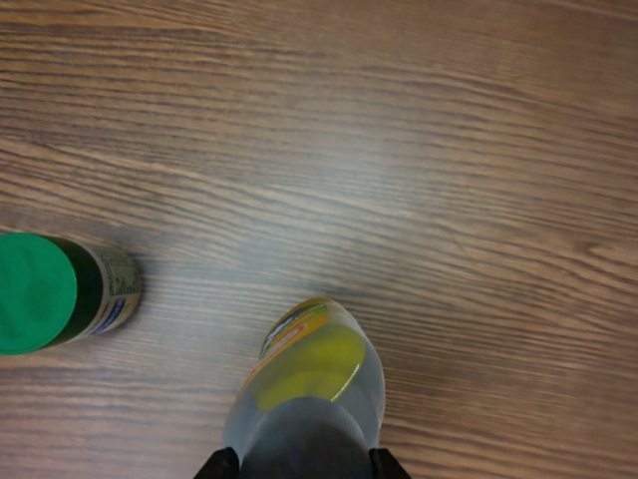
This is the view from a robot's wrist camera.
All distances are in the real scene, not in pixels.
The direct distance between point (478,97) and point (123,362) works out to 14.1 inches.
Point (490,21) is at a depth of 12.5 inches.
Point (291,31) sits 12.2 inches from the camera.
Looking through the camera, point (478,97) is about 12.2 inches away.
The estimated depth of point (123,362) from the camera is 11.0 inches.
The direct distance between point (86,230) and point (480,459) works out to 14.1 inches.
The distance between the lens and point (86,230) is 11.3 inches.
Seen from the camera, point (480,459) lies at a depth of 11.1 inches.
